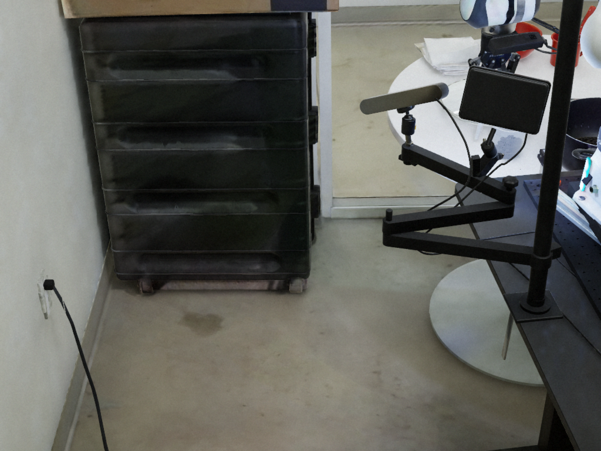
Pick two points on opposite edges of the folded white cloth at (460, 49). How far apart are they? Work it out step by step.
True size ≈ 14.4 cm
Edges: (427, 51), (479, 49)
Apparent size = √((479 - 427)² + (51 - 49)²) = 52 px
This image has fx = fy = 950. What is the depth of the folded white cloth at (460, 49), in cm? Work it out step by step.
Distance from the camera = focal length × true size / apparent size = 950 × 14.4 / 52 = 263.1 cm
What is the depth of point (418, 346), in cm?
282.9
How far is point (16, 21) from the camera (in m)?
2.189
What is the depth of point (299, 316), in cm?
295.0
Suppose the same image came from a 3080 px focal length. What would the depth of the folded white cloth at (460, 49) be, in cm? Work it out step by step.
Distance from the camera = focal length × true size / apparent size = 3080 × 14.4 / 52 = 852.9 cm
